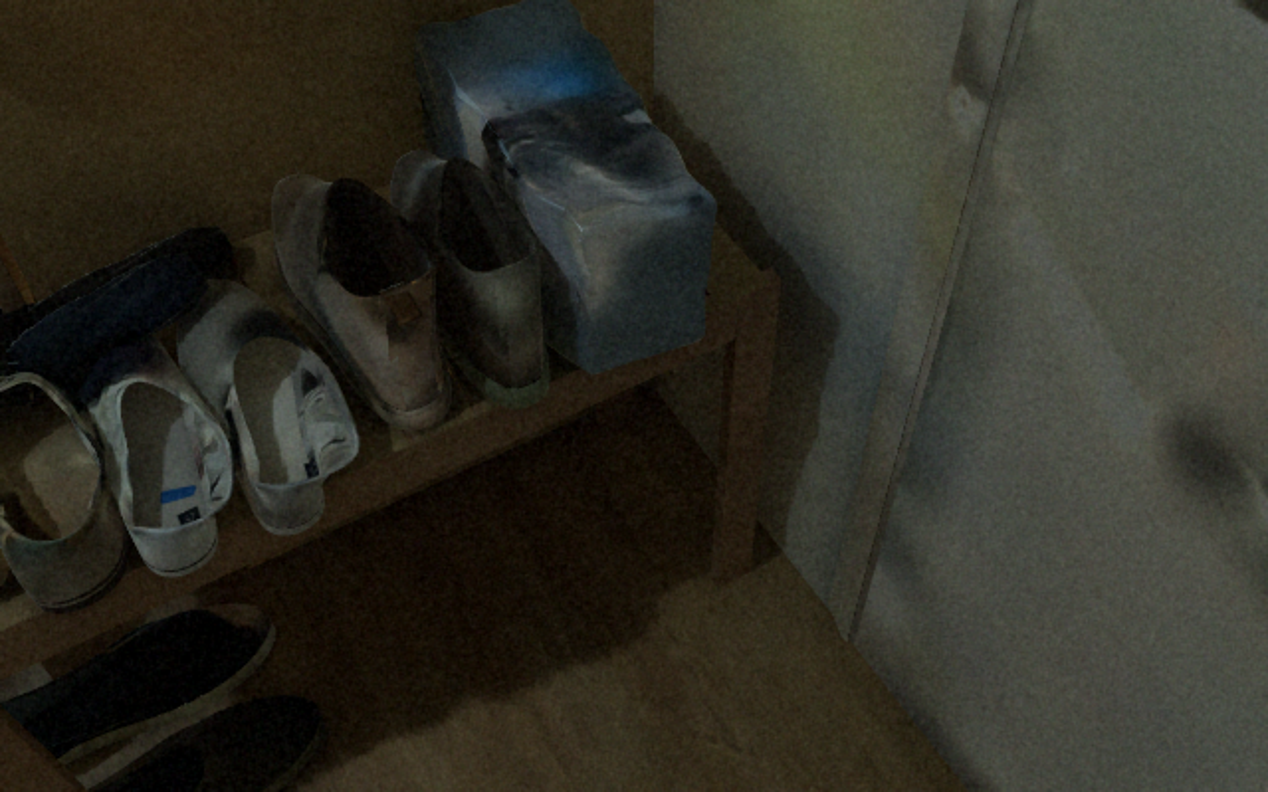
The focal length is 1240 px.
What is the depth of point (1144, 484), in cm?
77.2
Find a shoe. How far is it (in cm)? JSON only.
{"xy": [377, 305], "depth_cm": 79.9}
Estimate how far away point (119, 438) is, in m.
0.832
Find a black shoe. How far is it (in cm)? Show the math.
Location: (218, 650)
Edge pixels: (122, 635), (167, 724)
Size in the image = √((167 − 122)² + (724 − 635)²) = 100 px
True size ≈ 9.9 cm
Depth = focal length × true size ÷ size in the image = 1240 × 9.9 ÷ 100 = 122.8 cm
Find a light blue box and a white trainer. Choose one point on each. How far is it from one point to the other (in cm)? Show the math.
Light blue box: pixel (615, 301), depth ≈ 86.7 cm
White trainer: pixel (183, 497), depth ≈ 84.5 cm
Gap in the image plane ≈ 32.4 cm
Depth gap = 86.7 − 84.5 = 2.2 cm
Total distance = √(gap in the image plane² + depth gap²) = √(32.4² + 2.2²) = 32.5 cm
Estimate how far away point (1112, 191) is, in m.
0.696
